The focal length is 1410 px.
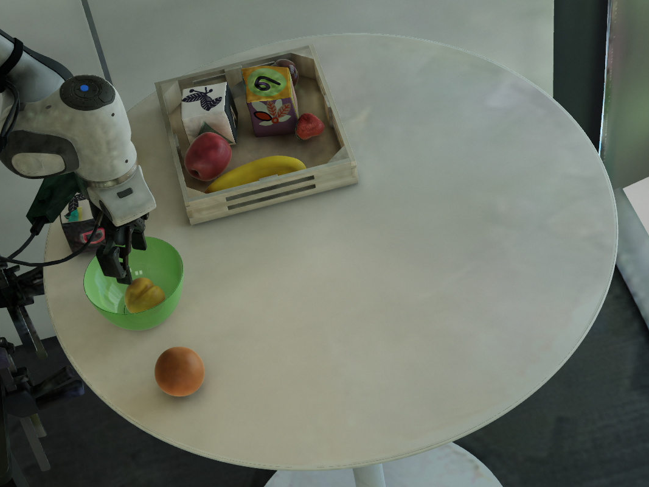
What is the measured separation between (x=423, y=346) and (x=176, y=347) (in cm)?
36.2

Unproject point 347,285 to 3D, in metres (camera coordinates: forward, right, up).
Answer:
(2.166, 0.035, -0.064)

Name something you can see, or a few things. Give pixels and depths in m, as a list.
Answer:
- red apple (203, 156): 2.286 m
- red strawberry (307, 125): 2.342 m
- toy cube (265, 105): 2.337 m
- round fruit (175, 378): 2.010 m

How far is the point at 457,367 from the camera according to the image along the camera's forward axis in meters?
2.04

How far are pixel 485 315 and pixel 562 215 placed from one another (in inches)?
9.08

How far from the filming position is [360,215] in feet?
7.41

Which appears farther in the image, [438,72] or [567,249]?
[438,72]

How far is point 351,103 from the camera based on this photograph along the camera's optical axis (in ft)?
7.97

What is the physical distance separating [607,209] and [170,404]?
0.74 meters

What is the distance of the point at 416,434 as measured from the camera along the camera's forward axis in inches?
77.80

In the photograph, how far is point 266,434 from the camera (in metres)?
2.00

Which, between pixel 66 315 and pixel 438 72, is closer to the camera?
pixel 66 315

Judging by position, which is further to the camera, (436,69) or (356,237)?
(436,69)

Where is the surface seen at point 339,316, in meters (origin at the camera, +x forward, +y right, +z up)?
(2.128, 0.023, -0.110)

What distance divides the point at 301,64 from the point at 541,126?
1.420 ft

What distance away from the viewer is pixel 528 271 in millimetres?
2147

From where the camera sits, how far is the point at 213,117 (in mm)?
2331

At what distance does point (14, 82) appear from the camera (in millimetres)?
1910
